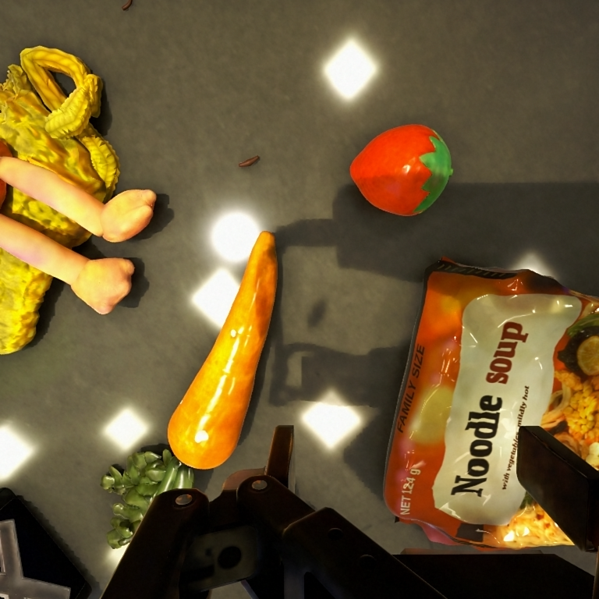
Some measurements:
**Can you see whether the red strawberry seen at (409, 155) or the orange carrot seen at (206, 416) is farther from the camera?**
orange carrot

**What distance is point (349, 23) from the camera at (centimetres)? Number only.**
22.0

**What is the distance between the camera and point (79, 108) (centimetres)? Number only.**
20.8

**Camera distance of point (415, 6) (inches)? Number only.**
8.6

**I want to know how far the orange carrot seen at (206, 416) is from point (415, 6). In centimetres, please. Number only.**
25.0

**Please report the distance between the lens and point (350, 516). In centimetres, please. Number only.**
26.4

